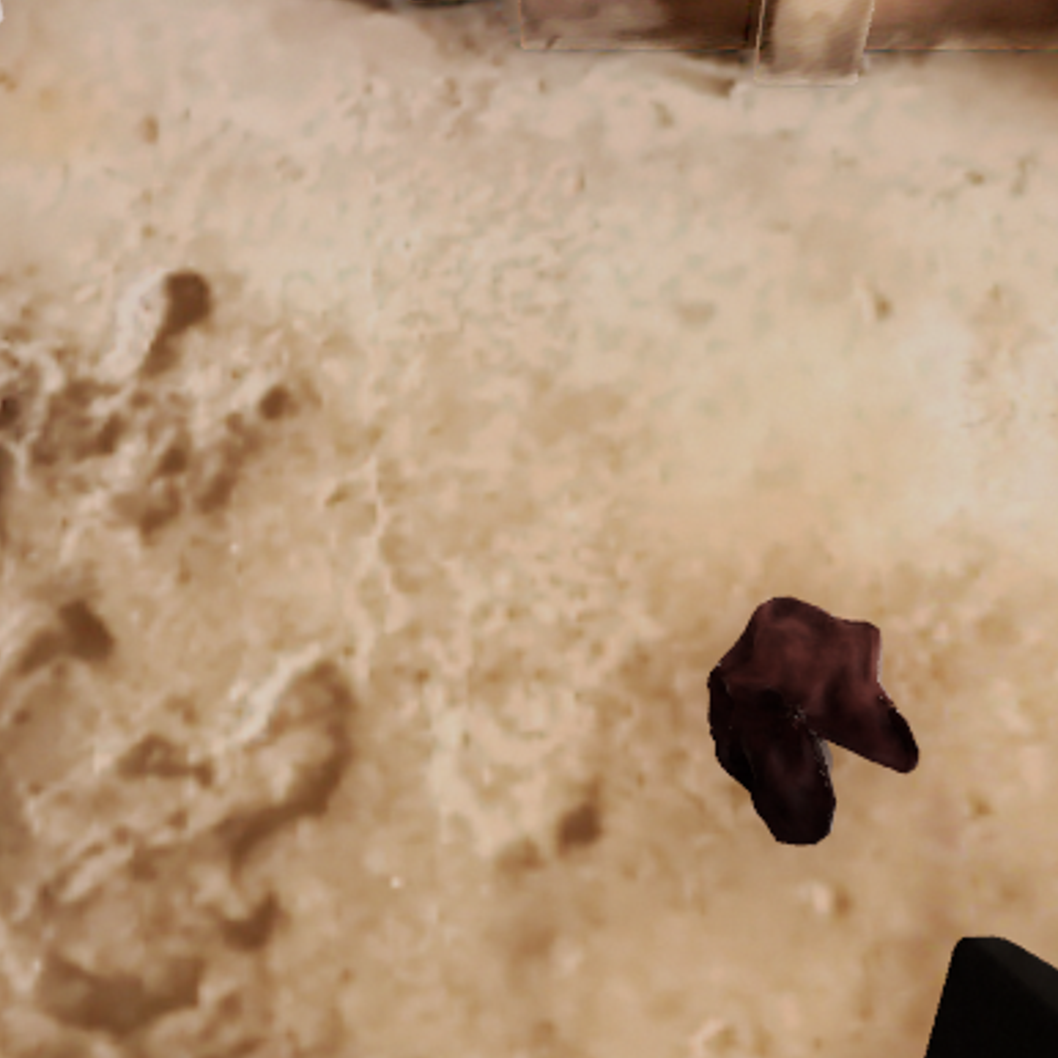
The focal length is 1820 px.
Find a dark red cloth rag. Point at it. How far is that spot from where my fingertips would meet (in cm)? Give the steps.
Where the fingertips would meet: at (239, 995), depth ~ 11.6 cm
Dark red cloth rag: at (788, 653), depth ~ 74.1 cm
Forward = object depth - fingertip depth = 74.1 - 11.6 = 62.5 cm
Right of the fingertips ~ 20.9 cm
Down from the fingertips ~ 0.8 cm
Straight-line distance = sqrt(forward**2 + right**2 + down**2) = sqrt(62.5**2 + 20.9**2 + 0.8**2) = 65.9 cm
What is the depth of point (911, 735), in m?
0.732
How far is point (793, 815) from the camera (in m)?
0.726
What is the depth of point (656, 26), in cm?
86.7
